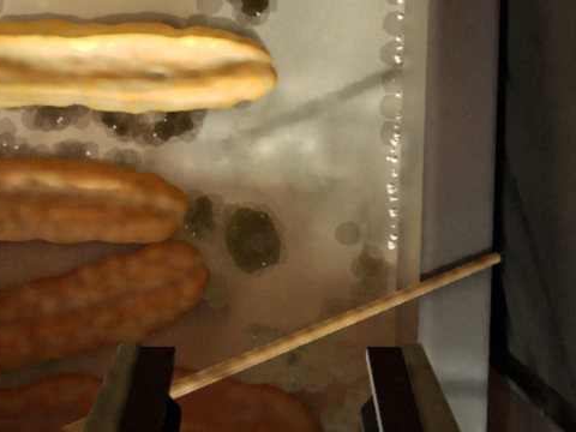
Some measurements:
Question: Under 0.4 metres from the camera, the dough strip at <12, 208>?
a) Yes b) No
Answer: b

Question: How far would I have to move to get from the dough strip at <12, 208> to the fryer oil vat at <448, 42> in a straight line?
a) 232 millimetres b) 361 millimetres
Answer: b

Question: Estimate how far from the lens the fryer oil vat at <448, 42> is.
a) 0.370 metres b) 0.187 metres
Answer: a

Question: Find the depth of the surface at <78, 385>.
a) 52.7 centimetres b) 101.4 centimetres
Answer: a

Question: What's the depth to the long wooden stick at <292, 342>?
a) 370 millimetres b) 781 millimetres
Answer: a

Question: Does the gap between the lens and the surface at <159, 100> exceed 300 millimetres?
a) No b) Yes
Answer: b

